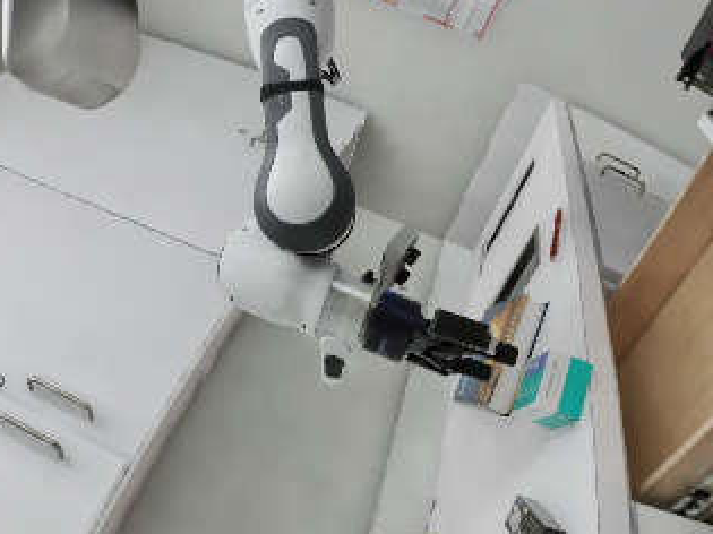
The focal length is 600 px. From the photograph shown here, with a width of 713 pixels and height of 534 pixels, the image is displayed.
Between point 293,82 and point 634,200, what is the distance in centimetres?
86.7

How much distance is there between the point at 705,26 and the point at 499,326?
2.348 feet

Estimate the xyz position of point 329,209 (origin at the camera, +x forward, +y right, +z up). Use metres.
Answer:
(0.557, -0.026, 0.054)

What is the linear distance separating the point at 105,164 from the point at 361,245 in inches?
33.38

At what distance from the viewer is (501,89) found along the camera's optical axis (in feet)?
5.403

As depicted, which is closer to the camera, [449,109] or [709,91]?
[709,91]

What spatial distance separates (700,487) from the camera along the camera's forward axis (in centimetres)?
52.4

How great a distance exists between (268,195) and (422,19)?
124.0cm

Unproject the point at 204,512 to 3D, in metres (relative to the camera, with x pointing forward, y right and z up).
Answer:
(1.001, -0.284, -0.438)

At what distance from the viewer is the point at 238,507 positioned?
1029mm

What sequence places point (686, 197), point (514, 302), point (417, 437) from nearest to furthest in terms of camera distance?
point (686, 197)
point (514, 302)
point (417, 437)

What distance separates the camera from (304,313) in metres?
0.642

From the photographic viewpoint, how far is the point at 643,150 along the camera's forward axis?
1507mm

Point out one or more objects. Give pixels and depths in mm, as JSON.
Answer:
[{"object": "open wooden drawer", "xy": [700, 385], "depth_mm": 651}, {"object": "cabinet door", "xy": [98, 322], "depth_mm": 854}]

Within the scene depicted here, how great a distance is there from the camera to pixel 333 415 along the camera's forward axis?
1.270 metres

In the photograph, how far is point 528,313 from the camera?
90.6 centimetres

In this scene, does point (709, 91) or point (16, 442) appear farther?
point (709, 91)

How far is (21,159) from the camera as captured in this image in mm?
1101
